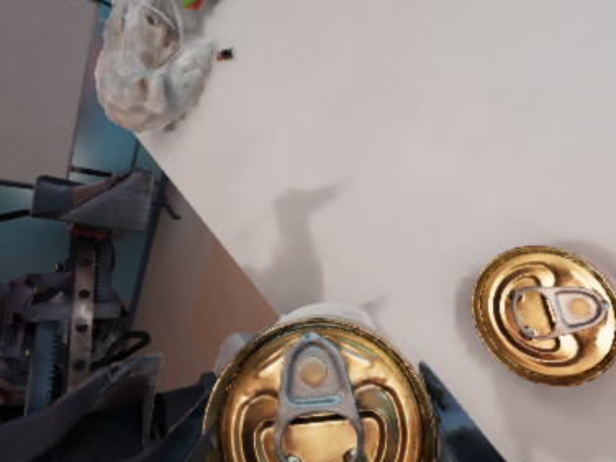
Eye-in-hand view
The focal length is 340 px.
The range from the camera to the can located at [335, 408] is 8.0 centimetres.
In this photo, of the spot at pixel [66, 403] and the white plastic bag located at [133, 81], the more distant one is the white plastic bag located at [133, 81].
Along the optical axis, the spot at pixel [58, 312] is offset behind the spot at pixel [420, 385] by 12.9 centimetres.
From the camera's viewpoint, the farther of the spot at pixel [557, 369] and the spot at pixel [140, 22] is the spot at pixel [140, 22].
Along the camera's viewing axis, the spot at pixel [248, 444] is 8.4 centimetres out.
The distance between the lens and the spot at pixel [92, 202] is 19.9 centimetres.
